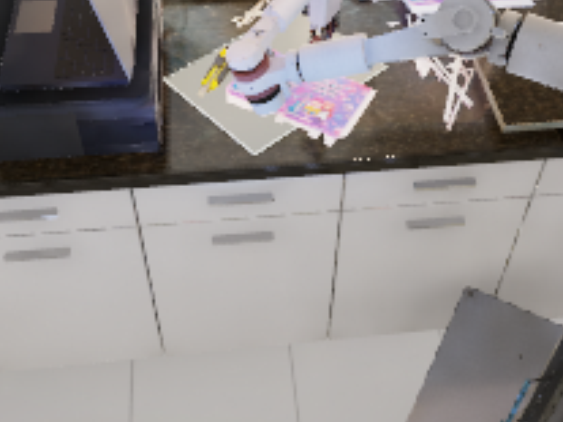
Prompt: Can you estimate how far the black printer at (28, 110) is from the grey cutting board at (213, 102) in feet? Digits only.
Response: 1.3

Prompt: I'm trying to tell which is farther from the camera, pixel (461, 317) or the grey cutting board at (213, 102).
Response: pixel (461, 317)

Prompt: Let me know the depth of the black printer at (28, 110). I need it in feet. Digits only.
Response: 5.0

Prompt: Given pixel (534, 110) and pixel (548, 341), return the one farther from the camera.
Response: pixel (548, 341)

